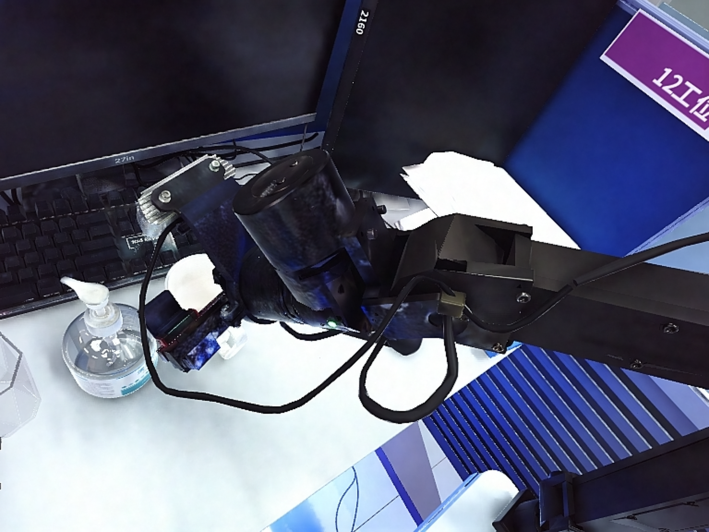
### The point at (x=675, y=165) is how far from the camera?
I'd say 0.579 m.

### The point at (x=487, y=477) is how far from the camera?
I'd say 0.547 m.

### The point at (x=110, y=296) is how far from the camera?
I'd say 0.519 m.

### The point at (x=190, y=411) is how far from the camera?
I'd say 0.470 m.

